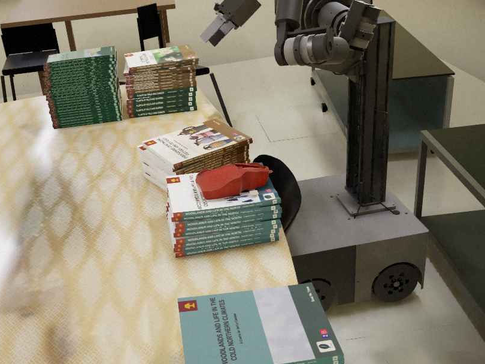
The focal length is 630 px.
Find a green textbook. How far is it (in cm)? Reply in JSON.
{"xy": [57, 59], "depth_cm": 249.0}
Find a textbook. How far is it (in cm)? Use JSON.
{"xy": [153, 57], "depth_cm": 248.5}
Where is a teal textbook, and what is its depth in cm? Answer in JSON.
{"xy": [266, 344], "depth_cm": 111.8}
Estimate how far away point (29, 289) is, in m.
1.547
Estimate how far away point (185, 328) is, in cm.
117.3
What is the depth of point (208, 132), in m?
1.963
